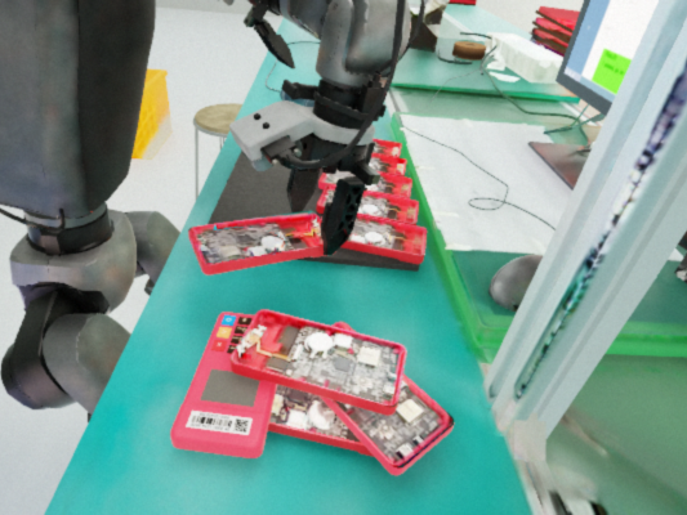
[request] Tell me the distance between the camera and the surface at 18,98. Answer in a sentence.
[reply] From the viewpoint of this photo, the surface at 18,98 is 34.7 cm away.
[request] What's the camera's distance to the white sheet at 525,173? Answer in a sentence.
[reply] The estimated depth of the white sheet at 525,173 from the camera is 70.6 cm.
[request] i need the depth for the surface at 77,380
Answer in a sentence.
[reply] From where the picture was taken, the surface at 77,380 is about 45.4 cm away.
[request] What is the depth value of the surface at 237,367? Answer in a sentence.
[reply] In camera coordinates, the surface at 237,367 has a depth of 33.3 cm.
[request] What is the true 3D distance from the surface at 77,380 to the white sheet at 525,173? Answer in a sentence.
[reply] The 3D distance between the surface at 77,380 and the white sheet at 525,173 comes to 65.6 cm.
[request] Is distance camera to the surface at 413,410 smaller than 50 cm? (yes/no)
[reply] yes
